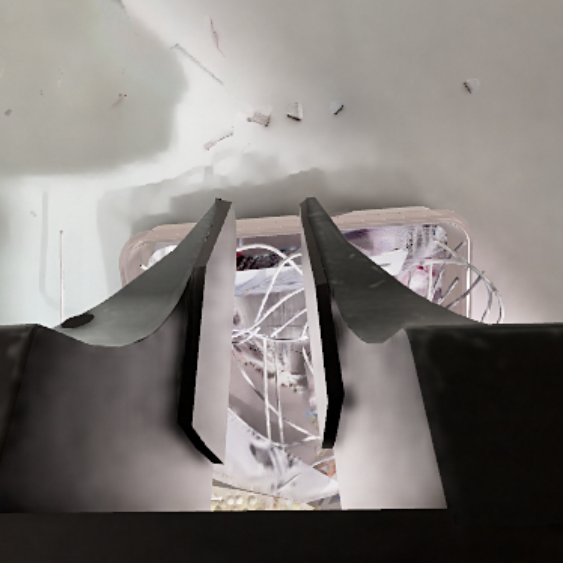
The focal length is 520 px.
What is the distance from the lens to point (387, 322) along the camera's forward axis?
0.072 meters

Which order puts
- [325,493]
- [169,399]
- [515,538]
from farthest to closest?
[325,493]
[169,399]
[515,538]

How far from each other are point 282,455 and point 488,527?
0.714 feet

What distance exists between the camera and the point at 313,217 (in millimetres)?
127

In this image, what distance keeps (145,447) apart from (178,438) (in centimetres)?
2.1

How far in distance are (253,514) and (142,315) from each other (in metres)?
0.053

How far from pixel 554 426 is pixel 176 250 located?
8.7cm

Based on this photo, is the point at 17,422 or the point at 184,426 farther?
the point at 184,426

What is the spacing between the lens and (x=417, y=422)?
38 mm

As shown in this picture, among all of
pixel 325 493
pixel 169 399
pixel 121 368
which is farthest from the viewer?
pixel 325 493

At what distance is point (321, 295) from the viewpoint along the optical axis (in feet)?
0.304

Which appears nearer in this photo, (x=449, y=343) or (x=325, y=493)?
(x=449, y=343)

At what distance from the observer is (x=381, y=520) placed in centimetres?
3.3

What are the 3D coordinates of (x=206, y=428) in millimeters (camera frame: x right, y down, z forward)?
(-14, 27, 102)

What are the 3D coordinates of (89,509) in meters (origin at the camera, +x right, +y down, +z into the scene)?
(-0.018, 0.021, 0.050)

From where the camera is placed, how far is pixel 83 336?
7.0 centimetres

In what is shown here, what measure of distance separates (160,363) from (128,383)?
0.015m

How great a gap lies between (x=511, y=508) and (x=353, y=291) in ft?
0.184

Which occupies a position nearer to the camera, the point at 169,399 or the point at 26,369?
the point at 26,369

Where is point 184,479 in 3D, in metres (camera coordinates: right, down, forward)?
(-0.017, 0.033, 0.095)

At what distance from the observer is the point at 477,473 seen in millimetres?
34

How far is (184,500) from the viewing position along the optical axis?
3.74 inches

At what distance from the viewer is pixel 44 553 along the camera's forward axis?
32mm
